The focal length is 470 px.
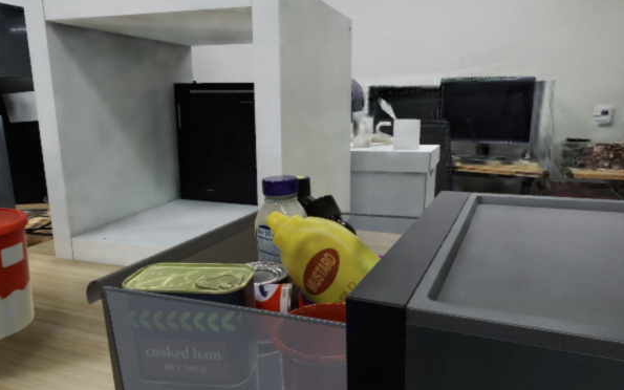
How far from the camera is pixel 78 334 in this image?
1.754ft

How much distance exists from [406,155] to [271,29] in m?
0.631

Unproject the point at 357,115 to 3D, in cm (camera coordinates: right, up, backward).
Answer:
(12.4, 21.7, -128.3)

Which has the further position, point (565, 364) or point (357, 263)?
point (357, 263)

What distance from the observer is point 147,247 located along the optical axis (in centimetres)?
72.1

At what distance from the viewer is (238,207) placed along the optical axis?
3.181 feet

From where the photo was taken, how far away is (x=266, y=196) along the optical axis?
517mm

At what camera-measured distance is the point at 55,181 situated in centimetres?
75.1

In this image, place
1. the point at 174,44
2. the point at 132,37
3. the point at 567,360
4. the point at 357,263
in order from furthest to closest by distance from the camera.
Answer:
the point at 174,44, the point at 132,37, the point at 357,263, the point at 567,360

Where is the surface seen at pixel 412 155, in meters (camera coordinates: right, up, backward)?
(0.246, 0.096, -1.139)

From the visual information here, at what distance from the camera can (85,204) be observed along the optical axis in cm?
79.0

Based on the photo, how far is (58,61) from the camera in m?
0.722

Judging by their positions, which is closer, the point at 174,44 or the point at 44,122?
the point at 44,122

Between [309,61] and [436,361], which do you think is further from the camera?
[309,61]

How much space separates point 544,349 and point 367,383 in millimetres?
95

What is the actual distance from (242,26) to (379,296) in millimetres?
626

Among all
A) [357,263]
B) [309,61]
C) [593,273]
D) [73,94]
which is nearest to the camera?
[593,273]

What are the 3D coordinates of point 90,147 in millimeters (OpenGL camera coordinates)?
(-375, 81, -794)

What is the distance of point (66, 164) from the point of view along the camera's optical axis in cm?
74.8

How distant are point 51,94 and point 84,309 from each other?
13.40 inches

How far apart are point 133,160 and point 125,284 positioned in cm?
58.1

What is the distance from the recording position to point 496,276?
305 mm

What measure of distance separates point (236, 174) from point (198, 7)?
16.50 inches
